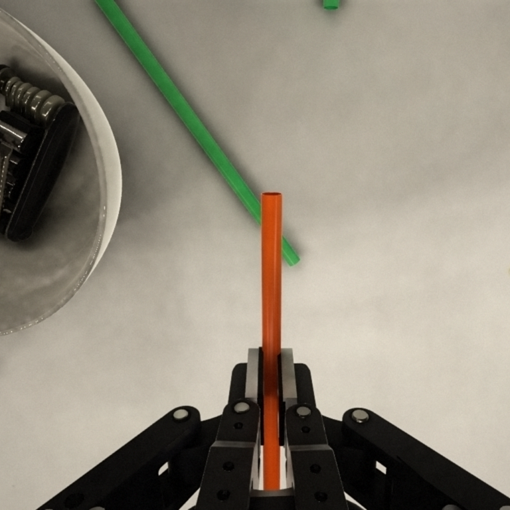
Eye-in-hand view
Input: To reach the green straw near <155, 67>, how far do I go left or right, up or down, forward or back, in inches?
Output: You'd move 2.5 in to the left, 5.2 in up and 3.5 in forward.
